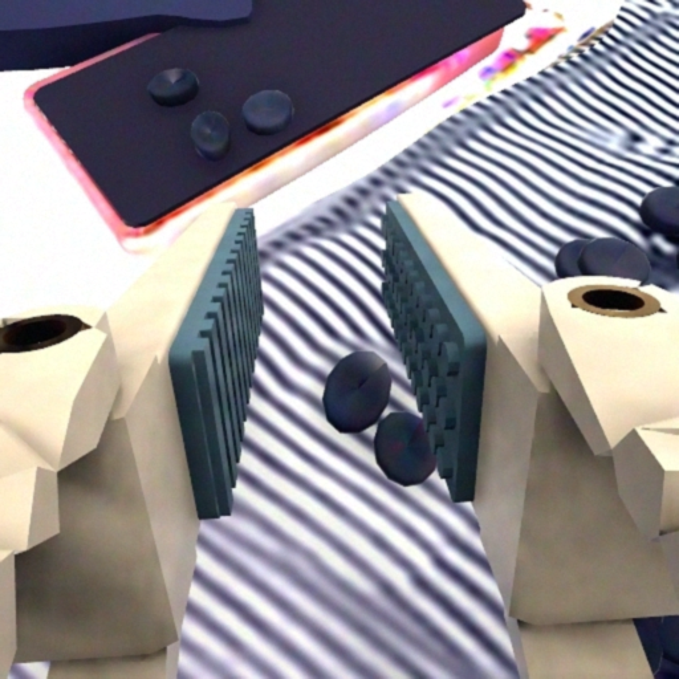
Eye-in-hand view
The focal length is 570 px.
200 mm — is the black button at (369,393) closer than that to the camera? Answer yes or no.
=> Yes
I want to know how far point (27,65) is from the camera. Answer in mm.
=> 190 mm
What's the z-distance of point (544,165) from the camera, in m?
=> 0.164 m
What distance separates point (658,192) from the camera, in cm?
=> 14.2 cm
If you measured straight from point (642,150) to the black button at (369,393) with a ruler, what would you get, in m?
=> 0.114 m
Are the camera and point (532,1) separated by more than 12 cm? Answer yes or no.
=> Yes
